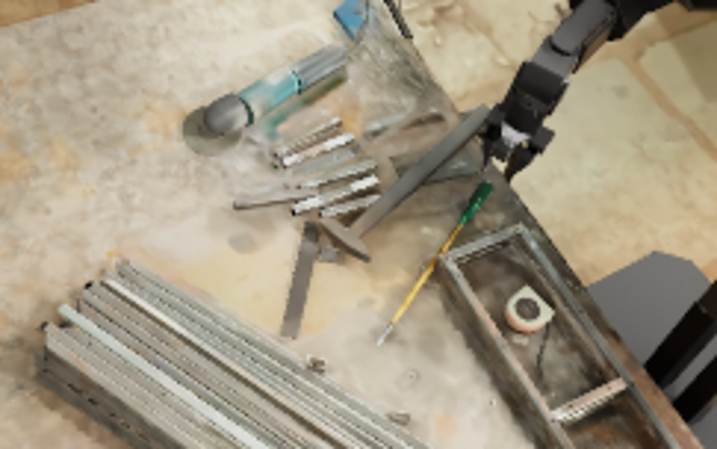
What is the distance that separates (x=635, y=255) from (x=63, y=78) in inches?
63.84

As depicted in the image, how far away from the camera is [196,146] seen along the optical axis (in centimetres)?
173.7

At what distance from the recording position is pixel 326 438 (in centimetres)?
143.1

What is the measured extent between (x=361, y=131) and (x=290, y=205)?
7.98 inches

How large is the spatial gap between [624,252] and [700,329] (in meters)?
0.766

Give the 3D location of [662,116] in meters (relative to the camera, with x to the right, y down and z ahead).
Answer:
(0.881, -0.314, 3.077)

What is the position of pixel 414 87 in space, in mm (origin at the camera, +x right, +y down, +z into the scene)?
(100, -246, 1885)

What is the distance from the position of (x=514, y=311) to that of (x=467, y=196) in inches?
9.39

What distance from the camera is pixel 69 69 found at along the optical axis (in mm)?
1793

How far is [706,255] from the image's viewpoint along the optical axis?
2.819 meters

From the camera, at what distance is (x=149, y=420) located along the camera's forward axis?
1389 millimetres

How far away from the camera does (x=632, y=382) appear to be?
157.3cm

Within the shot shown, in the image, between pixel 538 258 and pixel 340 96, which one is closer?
pixel 538 258

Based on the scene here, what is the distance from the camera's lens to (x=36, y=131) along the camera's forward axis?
67.40 inches

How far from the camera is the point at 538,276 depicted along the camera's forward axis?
1686mm

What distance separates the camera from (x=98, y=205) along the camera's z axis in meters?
1.651

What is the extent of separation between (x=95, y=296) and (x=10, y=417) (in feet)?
0.654

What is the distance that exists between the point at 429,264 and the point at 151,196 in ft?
1.494

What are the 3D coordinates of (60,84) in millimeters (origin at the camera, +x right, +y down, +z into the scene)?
(-507, -239, 1773)
